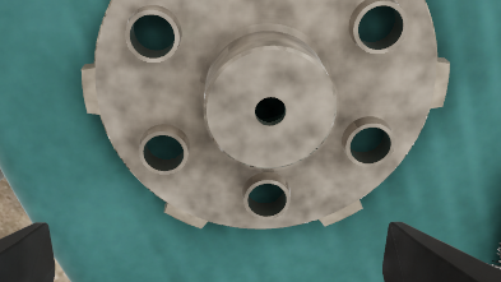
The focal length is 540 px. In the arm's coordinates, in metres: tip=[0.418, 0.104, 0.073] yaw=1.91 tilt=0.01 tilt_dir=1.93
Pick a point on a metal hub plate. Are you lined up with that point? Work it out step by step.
Metal hub plate: pixel (319, 10)
Where the gripper would land: (219, 136)
Gap right in the image ≈ 0.033 m
Gap up in the image ≈ 0.036 m
Image right, in the arm's axes = (cos(yaw), sin(yaw)) = (cos(1.91), sin(1.91)) = (-0.333, 0.943)
Image up, in the arm's axes = (-sin(yaw), cos(yaw)) = (-0.943, -0.333)
Move = gap right × image right + gap up × image up = 0.033 × (-0.333, 0.943) + 0.036 × (-0.943, -0.333) = (-0.045, 0.019) m
New position = tip + move = (0.418, 0.104) + (-0.045, 0.019) = (0.373, 0.123) m
Length of the move = √((-0.045)² + 0.019²) = 0.049 m
Lined up (within 0.02 m)? 0.049 ≥ 0.02, so no
